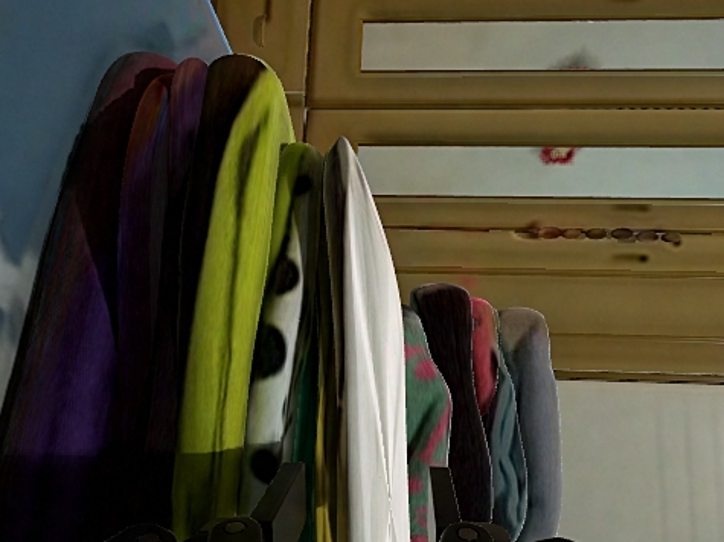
Along the approach axis only, how far from the fingertips to the white folded shirt at 368,302?
A. 79 mm
B. 134 mm
A
Give me the side offset to the lime folded shirt at 223,232, measured from the fingertips.
A. 56 mm left
B. 56 mm right
A
Q: lateral offset of the spot at pixel 290,207 from the end effector's fingertips.
A. 36 mm left
B. 36 mm right
A
Gripper needs to face the spot at pixel 288,166. What's the shift across and up/down?
A. 39 mm left and 115 mm up
B. 39 mm right and 115 mm up
C. 39 mm left and 115 mm down
D. 39 mm right and 115 mm down
A
Straight-line distance, gripper fingertips to the spot at pixel 328,227?
A. 207 mm
B. 101 mm
C. 24 mm
D. 50 mm
B
Work out how far the lime folded shirt at 223,232 is from the camera's viewpoint.
A. 107 mm
B. 177 mm
C. 486 mm
D. 293 mm
B
To get the lime folded shirt at 223,232 straight ahead of the gripper, up or down in its camera view?
A. up
B. down
A
